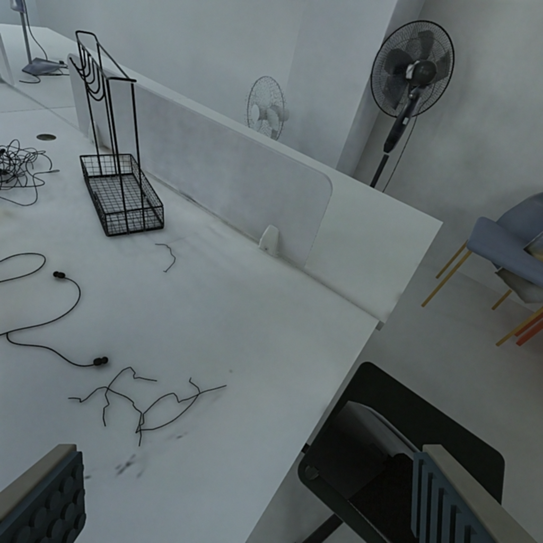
**Which lies at the greater depth: the standing fan near (422, 78) or the black wire rack near (96, 206)? Answer in JSON.**
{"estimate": "standing fan"}

**From this vantage point, how far off is point (287, 151) (centimetres)? Answer in JSON.**
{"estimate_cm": 119.7}

**Which object has the greater depth, point (0, 461) or the white desk divider panel near (284, 216)? Answer in JSON.**
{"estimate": "white desk divider panel near (284, 216)"}

**If you measured straight from the standing fan near (422, 78) to the white desk divider panel near (284, 216) with a ruler, what would you get (centimetres)? Answer in JSON.**
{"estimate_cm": 138.4}

**What's the camera depth reading for point (469, 476) (centimetres)? Answer in JSON.**
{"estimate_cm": 6.3}

**Estimate the camera's range to point (351, 303). Give it in centimetres. Answer in JSON.**
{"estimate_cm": 64.4}

**distance camera point (442, 400)
Give it in centimetres. Answer in JSON.**
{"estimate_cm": 140.8}

**Quick one: depth of point (245, 332) (centimetres)? Answer in JSON.**
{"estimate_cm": 53.1}

